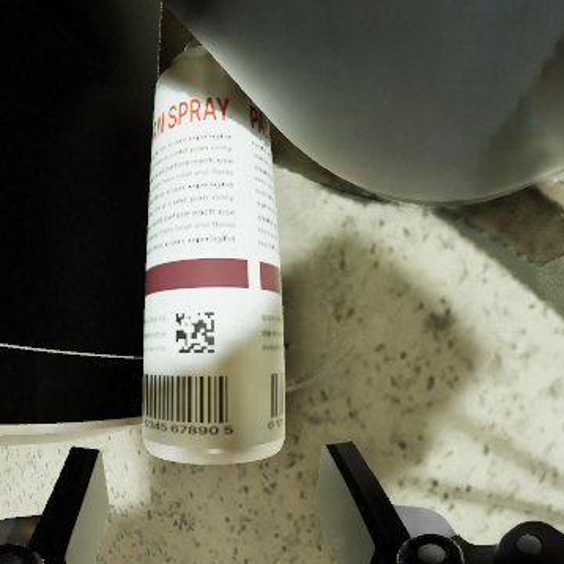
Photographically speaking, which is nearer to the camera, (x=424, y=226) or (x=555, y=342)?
(x=555, y=342)

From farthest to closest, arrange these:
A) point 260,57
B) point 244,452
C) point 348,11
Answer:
point 244,452 > point 260,57 > point 348,11

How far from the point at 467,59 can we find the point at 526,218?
0.10m

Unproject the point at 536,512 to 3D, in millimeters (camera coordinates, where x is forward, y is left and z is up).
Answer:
(121, -100, -91)

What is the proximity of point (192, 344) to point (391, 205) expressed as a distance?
3.80 inches

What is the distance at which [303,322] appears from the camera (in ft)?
0.56

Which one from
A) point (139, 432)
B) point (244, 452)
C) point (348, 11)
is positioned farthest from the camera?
point (139, 432)

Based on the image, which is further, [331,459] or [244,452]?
[244,452]

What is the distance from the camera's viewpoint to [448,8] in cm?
5.0

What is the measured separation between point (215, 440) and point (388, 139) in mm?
101

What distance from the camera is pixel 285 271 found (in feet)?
0.58

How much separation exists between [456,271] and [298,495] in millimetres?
108

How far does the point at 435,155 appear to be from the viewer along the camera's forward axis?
99mm

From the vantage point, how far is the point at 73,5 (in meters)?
0.14

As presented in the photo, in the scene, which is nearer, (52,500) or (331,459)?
(52,500)

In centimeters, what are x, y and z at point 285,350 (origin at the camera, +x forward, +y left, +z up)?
(17.2, -0.2, -2.9)

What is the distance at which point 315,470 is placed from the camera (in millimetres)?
158

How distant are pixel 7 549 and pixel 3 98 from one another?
13.5 cm

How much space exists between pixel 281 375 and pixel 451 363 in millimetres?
64

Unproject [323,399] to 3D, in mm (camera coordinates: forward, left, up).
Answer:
(163, -18, -48)

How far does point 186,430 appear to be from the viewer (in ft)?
0.40

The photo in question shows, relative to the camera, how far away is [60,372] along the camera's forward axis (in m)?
0.12

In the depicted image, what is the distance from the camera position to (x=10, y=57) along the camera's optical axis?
10.7cm
